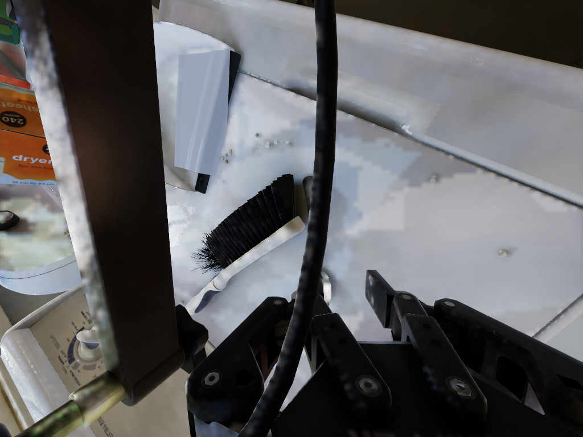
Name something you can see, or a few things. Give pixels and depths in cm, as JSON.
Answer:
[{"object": "pale blue-grey sheet", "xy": [200, 151], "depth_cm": 32.4}]

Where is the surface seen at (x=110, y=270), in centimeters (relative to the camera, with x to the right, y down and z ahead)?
(-6.3, 1.8, 7.6)

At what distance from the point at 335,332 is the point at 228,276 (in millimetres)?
253

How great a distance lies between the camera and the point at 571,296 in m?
0.18

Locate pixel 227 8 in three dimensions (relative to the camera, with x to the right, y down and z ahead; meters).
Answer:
(-0.083, -0.273, 0.284)

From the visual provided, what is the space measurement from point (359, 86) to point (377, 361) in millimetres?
245

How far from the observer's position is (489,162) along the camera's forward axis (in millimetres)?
190

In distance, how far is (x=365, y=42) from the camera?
0.22 meters

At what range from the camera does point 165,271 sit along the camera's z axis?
0.317 ft

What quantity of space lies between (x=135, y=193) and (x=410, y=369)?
0.11 m

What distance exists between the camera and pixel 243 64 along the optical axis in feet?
0.94

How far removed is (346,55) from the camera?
229mm

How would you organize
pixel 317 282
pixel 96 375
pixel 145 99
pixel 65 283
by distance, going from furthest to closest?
1. pixel 65 283
2. pixel 96 375
3. pixel 145 99
4. pixel 317 282

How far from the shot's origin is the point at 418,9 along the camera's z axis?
90.4cm

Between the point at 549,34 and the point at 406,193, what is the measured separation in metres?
1.12

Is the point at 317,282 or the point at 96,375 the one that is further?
the point at 96,375

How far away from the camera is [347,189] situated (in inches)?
9.60
